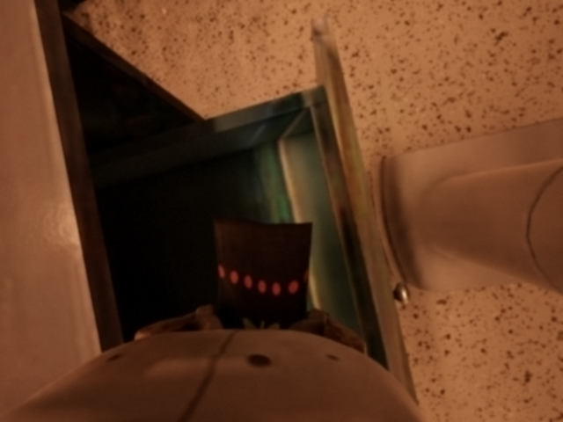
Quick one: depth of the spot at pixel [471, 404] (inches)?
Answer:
I'd say 34.9 in.
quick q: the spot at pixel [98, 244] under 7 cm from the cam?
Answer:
no
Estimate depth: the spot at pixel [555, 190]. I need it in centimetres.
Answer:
The spot at pixel [555, 190] sits about 26.2 cm away.
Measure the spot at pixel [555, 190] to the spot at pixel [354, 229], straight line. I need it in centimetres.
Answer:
The distance is about 18.9 cm.
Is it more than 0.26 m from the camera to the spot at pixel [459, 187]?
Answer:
yes
